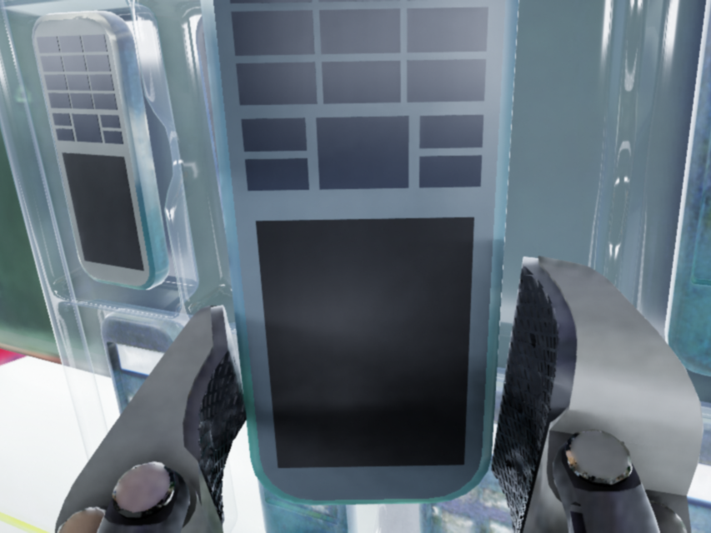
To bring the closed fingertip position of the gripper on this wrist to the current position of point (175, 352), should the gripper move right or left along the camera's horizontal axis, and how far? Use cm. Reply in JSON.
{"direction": "left", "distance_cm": 3.6}

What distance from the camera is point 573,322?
0.278 feet

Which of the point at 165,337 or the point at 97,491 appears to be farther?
the point at 165,337

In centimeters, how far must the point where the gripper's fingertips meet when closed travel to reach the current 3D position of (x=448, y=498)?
4.6

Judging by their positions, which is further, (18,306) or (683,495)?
(18,306)

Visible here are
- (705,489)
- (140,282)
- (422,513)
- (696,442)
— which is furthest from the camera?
(140,282)

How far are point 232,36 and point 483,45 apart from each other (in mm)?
42

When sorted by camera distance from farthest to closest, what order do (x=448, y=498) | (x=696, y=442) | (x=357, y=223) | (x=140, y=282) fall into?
(x=140, y=282) → (x=448, y=498) → (x=357, y=223) → (x=696, y=442)

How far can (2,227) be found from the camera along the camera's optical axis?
36.0cm

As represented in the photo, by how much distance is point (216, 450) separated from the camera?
10.9cm

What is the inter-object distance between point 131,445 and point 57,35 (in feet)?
0.773

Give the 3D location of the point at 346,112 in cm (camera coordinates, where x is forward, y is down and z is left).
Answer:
(10.4, -2.7, 0.2)

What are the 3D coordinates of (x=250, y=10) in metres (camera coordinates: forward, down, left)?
(0.099, -0.042, 0.017)

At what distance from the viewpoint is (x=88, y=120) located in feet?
0.907

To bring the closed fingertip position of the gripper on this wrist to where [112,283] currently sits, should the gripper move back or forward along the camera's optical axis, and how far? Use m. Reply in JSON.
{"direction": "forward", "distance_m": 0.178}

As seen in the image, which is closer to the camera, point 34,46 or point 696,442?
point 696,442

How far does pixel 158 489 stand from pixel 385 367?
0.173 ft

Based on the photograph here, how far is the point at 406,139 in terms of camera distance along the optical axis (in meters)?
0.105

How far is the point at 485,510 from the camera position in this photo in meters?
0.252

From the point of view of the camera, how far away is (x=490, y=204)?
0.108 metres

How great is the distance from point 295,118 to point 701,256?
0.144m

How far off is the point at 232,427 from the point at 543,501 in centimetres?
6.1

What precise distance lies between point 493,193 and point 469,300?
0.83 inches

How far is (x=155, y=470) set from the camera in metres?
0.081

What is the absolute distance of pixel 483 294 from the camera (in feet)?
0.376

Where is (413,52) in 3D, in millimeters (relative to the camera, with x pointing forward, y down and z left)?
(100, -36, -10)

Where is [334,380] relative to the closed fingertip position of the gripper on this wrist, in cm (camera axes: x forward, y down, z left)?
(-0.9, 1.4, 0.8)
